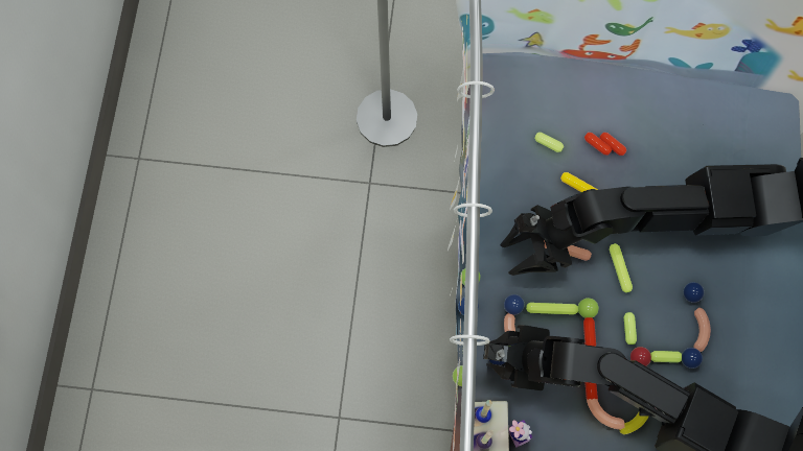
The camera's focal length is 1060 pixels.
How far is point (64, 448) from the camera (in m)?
2.52
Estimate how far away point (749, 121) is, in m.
1.97
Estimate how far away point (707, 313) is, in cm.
185.6
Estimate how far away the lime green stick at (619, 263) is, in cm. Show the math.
Actual span ~ 8.9 cm
Endpoints: (613, 244), (628, 292)
Apparent span = sqrt((628 - 613)**2 + (292 - 244)**2) = 50 px
Depth = focal length * actual span / apparent span = 1060 * 8.9 / 50 = 188.7 cm
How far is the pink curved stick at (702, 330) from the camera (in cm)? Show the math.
Actual span ~ 7.2 cm
Endpoints: (702, 309), (702, 350)
Apparent span = 350 - 309 = 41 px
Depth = focal length * actual span / apparent span = 1060 * 7.2 / 41 = 186.1 cm
